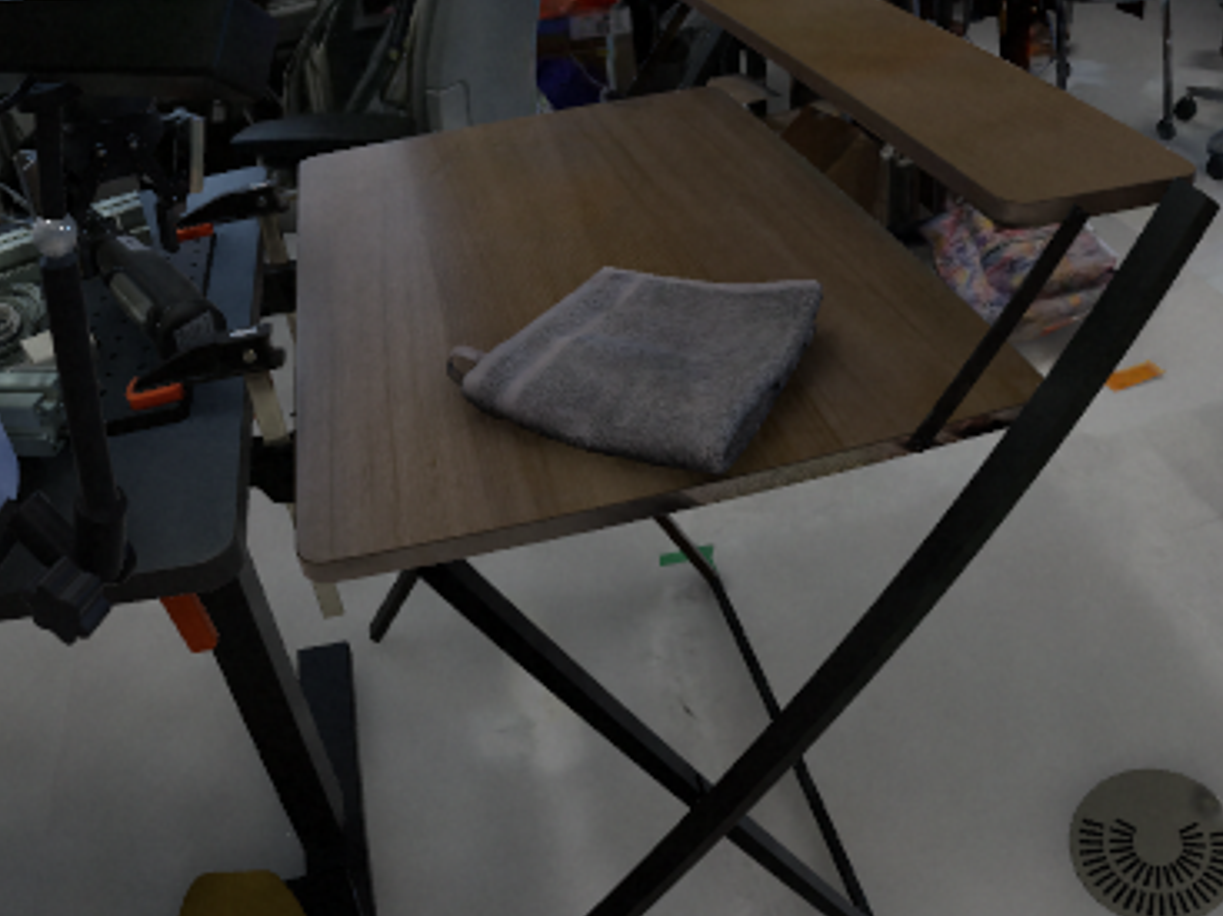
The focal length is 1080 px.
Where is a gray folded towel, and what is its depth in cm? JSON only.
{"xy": [728, 358], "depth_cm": 62.9}
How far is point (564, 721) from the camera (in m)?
1.29
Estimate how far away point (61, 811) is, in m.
1.24
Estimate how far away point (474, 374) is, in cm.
64.5
